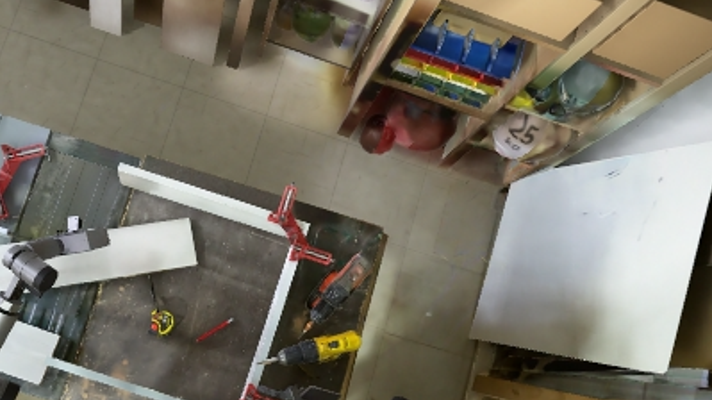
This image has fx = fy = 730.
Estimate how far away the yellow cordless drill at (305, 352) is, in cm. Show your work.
True span ≈ 24.1 cm
Opposite edges: (257, 364), (360, 340)
Span in pixels = √((360 − 257)² + (364 − 340)²) = 106 px
Depth = focal length × true span ÷ span in pixels = 730 × 24.1 ÷ 106 = 166.0 cm
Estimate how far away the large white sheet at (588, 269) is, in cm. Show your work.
True span ≈ 67.0 cm
Opposite edges: (567, 356), (617, 157)
Span in pixels = √((617 − 567)² + (356 − 157)²) = 205 px
Depth = focal length × true span ÷ span in pixels = 730 × 67.0 ÷ 205 = 238.6 cm
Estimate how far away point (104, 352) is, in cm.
178.7
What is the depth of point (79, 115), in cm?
275.9
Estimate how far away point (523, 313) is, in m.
2.601
